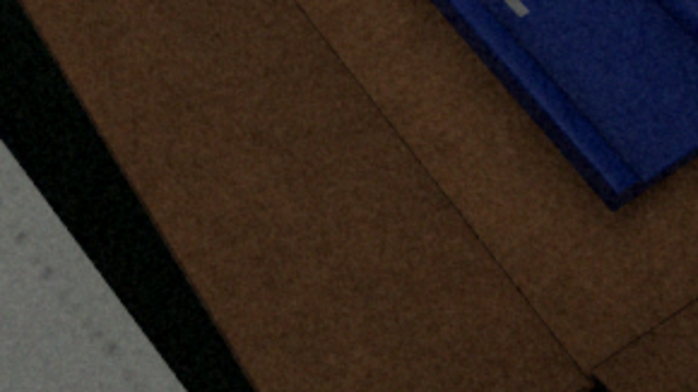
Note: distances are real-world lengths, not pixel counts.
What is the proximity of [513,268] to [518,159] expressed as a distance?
3.6cm

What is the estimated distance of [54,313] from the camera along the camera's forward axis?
304mm

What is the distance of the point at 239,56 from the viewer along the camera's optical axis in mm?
347

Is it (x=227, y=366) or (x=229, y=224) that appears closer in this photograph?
(x=229, y=224)

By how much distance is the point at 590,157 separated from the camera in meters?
0.32

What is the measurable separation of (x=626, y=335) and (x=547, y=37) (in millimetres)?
96

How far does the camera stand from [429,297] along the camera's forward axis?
0.31m

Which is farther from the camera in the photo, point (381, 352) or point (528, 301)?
point (528, 301)

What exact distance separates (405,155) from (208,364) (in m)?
0.09

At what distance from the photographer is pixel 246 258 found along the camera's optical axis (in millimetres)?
297

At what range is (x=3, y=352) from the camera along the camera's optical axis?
11.87 inches

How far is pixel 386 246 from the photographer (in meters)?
0.32

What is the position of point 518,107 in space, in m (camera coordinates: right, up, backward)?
(0.053, 0.028, -0.348)

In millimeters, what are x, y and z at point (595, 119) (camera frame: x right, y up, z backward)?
(74, 23, -333)

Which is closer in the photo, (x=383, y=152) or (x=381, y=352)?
(x=381, y=352)

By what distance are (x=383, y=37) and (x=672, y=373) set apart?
14.2cm

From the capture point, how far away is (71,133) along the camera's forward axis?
370 millimetres

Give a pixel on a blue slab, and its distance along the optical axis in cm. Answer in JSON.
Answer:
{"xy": [595, 39], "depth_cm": 34.3}
